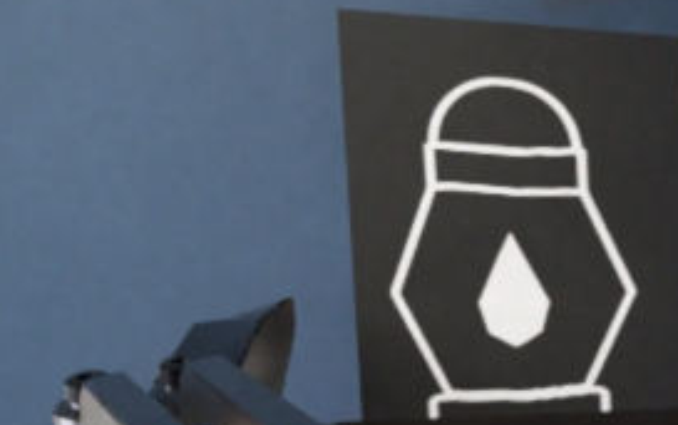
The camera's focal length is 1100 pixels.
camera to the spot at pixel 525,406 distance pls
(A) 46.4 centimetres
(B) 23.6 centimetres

(B)

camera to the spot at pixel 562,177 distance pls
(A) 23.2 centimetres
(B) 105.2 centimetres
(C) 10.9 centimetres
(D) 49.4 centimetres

(A)

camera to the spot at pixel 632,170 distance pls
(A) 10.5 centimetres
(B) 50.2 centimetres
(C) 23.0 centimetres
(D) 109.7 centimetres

(C)

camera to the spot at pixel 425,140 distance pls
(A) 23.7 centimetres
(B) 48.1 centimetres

(A)

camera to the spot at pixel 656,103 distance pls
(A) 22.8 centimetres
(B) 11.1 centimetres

(A)

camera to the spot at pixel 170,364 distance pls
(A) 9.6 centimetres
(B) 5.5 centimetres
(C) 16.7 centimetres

(C)

